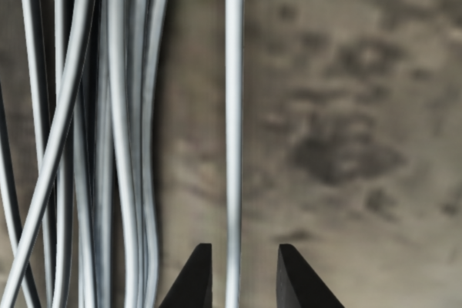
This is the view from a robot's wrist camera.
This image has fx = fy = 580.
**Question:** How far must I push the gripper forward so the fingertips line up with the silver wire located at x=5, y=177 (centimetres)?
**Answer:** 1.0

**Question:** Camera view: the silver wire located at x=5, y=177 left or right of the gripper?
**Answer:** left

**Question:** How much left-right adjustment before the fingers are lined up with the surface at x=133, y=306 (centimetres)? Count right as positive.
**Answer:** -2.8

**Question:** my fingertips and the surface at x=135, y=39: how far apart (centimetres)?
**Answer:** 5.6

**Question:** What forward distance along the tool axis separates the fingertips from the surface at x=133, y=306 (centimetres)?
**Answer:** 0.7

